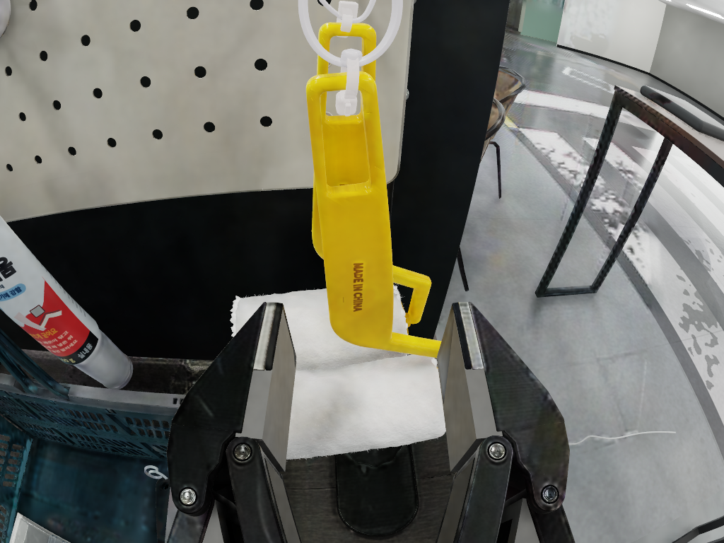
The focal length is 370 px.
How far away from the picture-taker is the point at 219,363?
3.25 inches

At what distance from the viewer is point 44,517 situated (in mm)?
235

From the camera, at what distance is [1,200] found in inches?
6.48

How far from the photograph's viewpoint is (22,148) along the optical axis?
14.6 cm

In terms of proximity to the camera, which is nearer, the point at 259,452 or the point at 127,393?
the point at 259,452

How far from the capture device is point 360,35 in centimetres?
8.4

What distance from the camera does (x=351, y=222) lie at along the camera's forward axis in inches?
3.79

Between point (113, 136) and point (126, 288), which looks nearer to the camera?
point (113, 136)

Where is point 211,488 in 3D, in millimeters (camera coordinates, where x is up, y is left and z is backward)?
(-45, 31, -63)

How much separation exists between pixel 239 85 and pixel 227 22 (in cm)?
3.1

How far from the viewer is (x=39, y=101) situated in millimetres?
131

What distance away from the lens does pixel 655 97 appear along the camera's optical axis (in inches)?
30.49

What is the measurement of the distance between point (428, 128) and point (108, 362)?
0.261 metres

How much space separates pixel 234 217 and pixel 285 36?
0.513ft

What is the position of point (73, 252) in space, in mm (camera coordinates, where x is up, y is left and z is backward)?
(18, 271, -277)

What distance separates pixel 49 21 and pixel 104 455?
0.403 m
